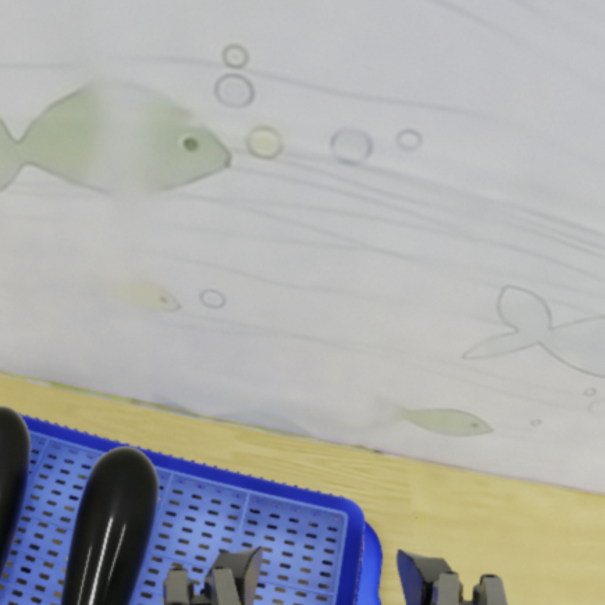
Point (130, 422) — depth? Tell me briefly.
Answer: In this image, the depth of point (130, 422) is roughly 446 millimetres.
What distance is point (430, 573) from the camera at? Tell me briefly.
Answer: Measured from the camera, point (430, 573) is 167 millimetres away.
Along the viewing direction, how far away is point (352, 451)? Tell me briefly.
Answer: From where the picture was taken, point (352, 451) is about 463 millimetres away.
Compute the norm of the vector from point (269, 601) to point (430, 573). Tell me briefly.
Answer: The Euclidean distance from point (269, 601) to point (430, 573) measures 137 millimetres.
Is point (166, 436) nearer than 1000 millimetres to the camera or not?
Answer: yes
Which lies at a shorter distance from the camera: point (552, 527) or point (269, 601)? Tell me briefly.
Answer: Between point (269, 601) and point (552, 527), the nearer to the camera turns out to be point (269, 601).
Tell me the distance between point (130, 422) and point (166, 436). Tell me briefly.
Answer: Point (130, 422) and point (166, 436) sit about 35 millimetres from each other.
Guess how far point (35, 481) is from the lens. Tell me briefly.
Answer: The distance from the camera to point (35, 481) is 291 millimetres.
